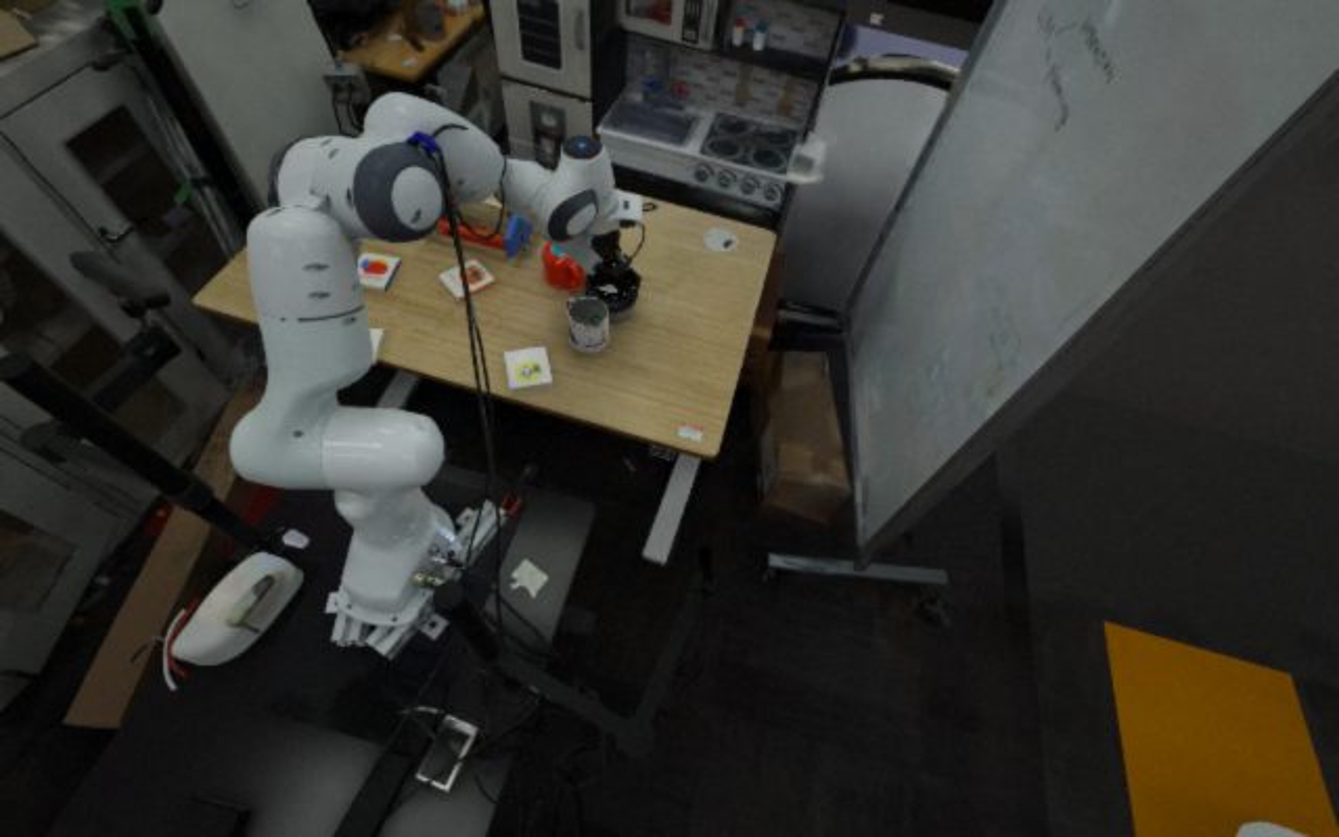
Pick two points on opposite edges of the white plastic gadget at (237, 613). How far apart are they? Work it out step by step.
Actual size ≈ 10.5 cm
Opposite edges: (213, 590), (259, 635)
Size in the image = √((259 − 213)² + (635 − 590)²) = 64 px
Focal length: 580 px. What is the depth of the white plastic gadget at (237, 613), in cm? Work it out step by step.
Depth = focal length × actual size / size in the image = 580 × 10.5 / 64 = 95.2 cm
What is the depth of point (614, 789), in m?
1.54
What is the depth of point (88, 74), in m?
1.37
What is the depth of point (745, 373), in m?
2.25
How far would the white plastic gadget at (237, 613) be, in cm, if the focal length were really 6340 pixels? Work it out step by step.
Depth = focal length × actual size / size in the image = 6340 × 10.5 / 64 = 1040.2 cm
